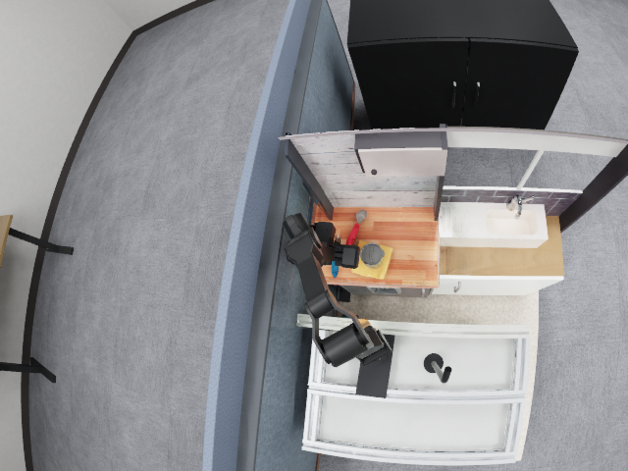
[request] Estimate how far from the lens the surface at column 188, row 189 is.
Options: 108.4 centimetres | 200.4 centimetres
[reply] 200.4 centimetres
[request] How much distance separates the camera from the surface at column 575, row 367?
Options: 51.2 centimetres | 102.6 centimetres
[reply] 102.6 centimetres
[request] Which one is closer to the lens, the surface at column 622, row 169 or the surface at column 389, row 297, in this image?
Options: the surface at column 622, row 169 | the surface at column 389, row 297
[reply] the surface at column 622, row 169
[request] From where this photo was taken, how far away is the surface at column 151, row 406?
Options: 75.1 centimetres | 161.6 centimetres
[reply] 161.6 centimetres
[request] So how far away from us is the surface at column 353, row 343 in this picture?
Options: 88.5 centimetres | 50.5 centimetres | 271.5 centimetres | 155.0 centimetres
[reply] 50.5 centimetres
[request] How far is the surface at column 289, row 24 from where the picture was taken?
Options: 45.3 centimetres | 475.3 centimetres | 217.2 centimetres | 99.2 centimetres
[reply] 99.2 centimetres
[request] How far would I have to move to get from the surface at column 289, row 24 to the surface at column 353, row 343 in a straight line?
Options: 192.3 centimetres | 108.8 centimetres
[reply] 108.8 centimetres
